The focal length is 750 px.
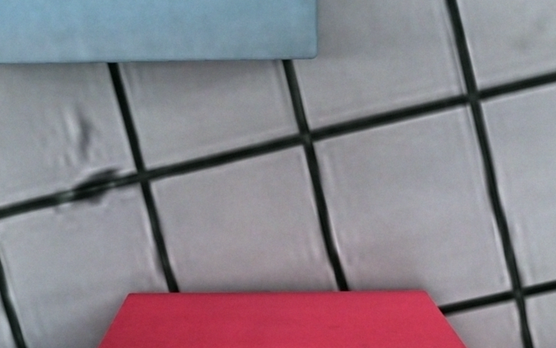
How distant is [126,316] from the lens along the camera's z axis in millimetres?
160

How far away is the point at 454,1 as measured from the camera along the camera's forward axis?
0.17 m

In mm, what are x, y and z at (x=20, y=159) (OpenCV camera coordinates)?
(-59, -3, 172)

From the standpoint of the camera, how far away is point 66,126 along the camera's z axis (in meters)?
0.17

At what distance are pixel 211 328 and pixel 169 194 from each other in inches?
1.38

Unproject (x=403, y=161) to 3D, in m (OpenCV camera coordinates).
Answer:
(0.029, -0.003, 0.173)

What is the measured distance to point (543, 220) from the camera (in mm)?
175

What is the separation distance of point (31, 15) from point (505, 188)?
11.6 cm

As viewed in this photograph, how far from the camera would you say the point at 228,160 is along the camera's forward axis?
17.3 centimetres

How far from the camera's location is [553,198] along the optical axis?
0.17 meters

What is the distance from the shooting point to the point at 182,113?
17.1 centimetres

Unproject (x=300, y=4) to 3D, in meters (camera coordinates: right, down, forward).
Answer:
(0.003, -0.022, 0.100)

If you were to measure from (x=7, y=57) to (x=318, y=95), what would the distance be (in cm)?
8.5

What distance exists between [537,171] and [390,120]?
0.04 metres

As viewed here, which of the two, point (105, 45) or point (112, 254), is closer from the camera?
point (105, 45)

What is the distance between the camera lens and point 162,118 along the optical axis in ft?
0.56

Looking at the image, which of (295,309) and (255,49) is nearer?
(255,49)

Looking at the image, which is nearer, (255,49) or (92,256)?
(255,49)

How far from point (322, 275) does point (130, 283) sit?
0.147 ft

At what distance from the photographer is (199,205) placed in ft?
0.57

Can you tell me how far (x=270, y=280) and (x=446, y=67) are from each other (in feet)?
0.21
